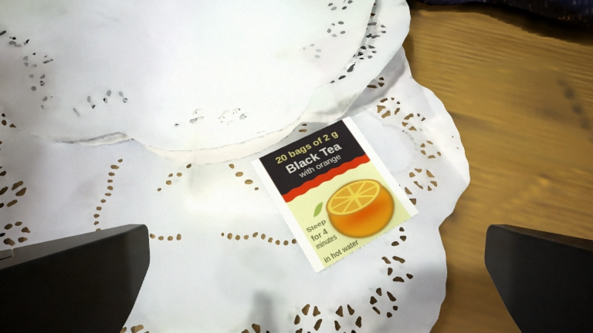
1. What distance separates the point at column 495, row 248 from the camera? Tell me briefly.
The point at column 495, row 248 is at a depth of 10.8 cm.
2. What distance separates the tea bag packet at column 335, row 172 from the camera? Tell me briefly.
The tea bag packet at column 335, row 172 is at a depth of 21.9 cm.
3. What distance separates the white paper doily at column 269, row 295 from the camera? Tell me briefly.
The white paper doily at column 269, row 295 is at a depth of 19.3 cm.
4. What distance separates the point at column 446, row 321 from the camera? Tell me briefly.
The point at column 446, row 321 is at a depth of 19.2 cm.
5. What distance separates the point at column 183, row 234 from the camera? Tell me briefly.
The point at column 183, row 234 is at a depth of 20.6 cm.
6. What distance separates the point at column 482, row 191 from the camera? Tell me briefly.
The point at column 482, row 191 is at a depth of 22.2 cm.
